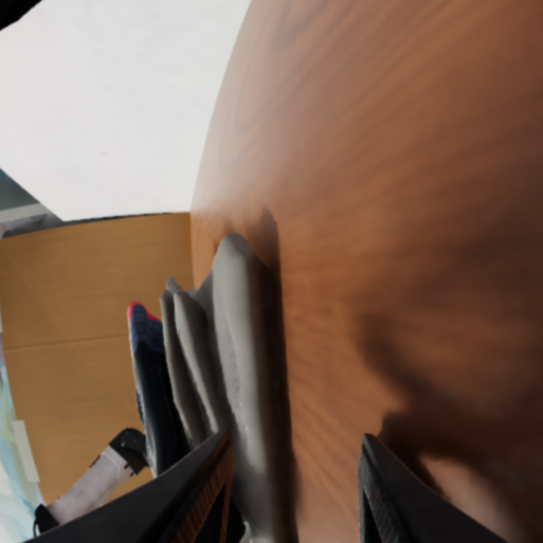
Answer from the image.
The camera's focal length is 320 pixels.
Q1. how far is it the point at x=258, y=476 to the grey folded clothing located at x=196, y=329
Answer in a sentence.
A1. The Euclidean distance from the point at x=258, y=476 to the grey folded clothing located at x=196, y=329 measures 0.10 m.

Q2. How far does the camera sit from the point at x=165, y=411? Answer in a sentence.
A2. The picture puts the point at x=165, y=411 at a depth of 0.20 m.

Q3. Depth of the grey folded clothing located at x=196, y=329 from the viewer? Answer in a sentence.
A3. The grey folded clothing located at x=196, y=329 has a depth from the camera of 0.19 m.

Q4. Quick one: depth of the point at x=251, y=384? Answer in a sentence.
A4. The point at x=251, y=384 lies at roughly 0.16 m from the camera.

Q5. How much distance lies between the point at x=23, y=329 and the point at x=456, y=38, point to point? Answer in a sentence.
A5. A string stretched from the point at x=23, y=329 to the point at x=456, y=38 would measure 1.01 m.

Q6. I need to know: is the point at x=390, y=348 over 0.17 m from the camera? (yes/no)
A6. No

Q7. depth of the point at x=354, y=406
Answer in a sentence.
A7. From the viewpoint of this photo, the point at x=354, y=406 is 0.10 m away.

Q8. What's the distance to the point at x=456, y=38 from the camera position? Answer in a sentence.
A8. Relative to the camera, the point at x=456, y=38 sits at a depth of 0.05 m.

